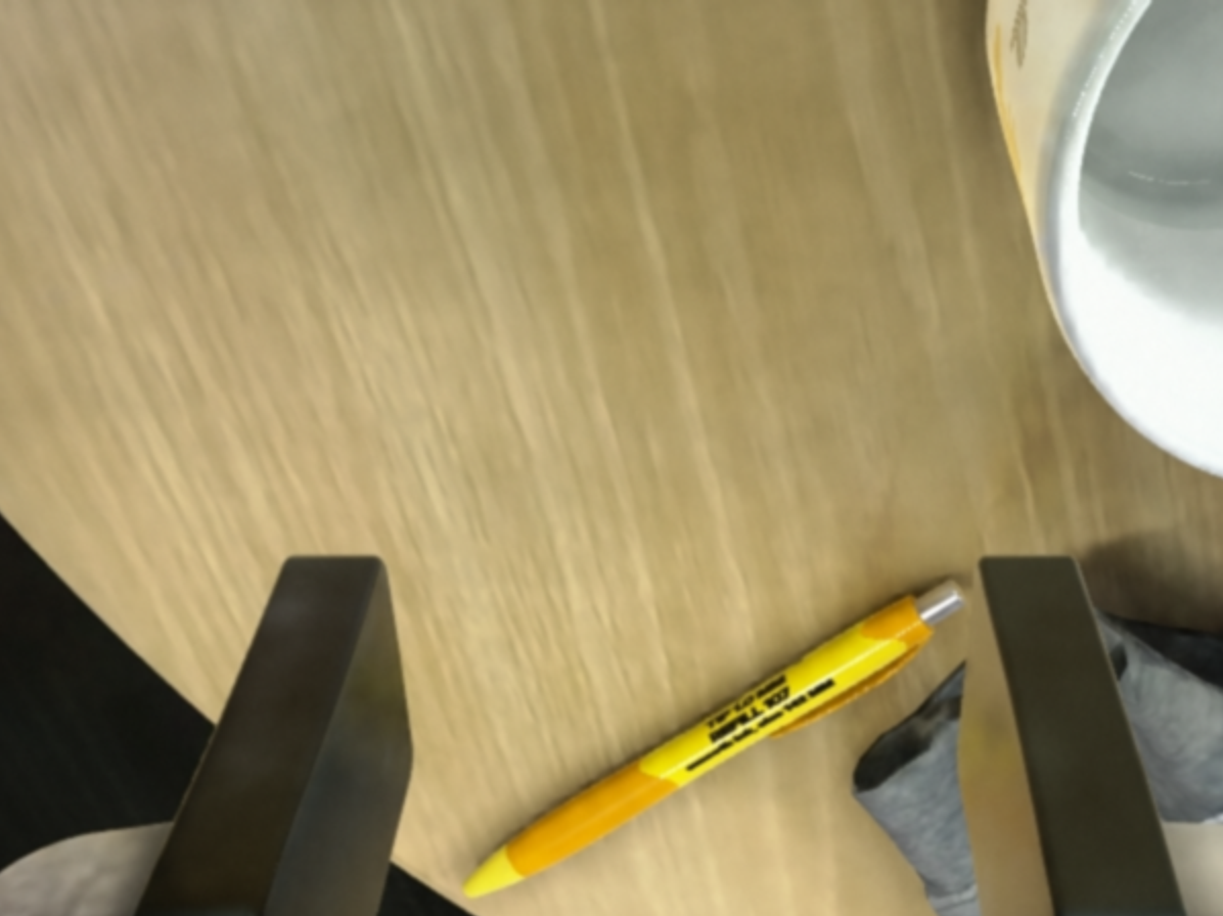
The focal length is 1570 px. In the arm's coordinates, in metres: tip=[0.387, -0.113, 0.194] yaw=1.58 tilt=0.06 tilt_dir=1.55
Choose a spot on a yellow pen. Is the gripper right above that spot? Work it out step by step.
Yellow pen: pixel (833, 665)
Spot straight below the gripper: (653, 27)
Offset right in the image ≈ 0.035 m
Offset up in the image ≈ -0.134 m
Image right, in the arm's axes = (cos(yaw), sin(yaw)) = (cos(1.58), sin(1.58)) = (-0.009, 1.000)
Image up, in the arm's axes = (-sin(yaw), cos(yaw)) = (-1.000, -0.009)
Move = offset right * image right + offset up * image up = 0.035 * (-0.009, 1.000) + (-0.134) * (-1.000, -0.009) = (0.134, 0.036) m
New position = tip + move = (0.387, -0.113) + (0.134, 0.036) = (0.521, -0.077) m
Distance to move = sqrt(0.134^2 + 0.036^2) = 0.139 m
Lined up (within 0.02 m)? 0.139 >= 0.02, so no
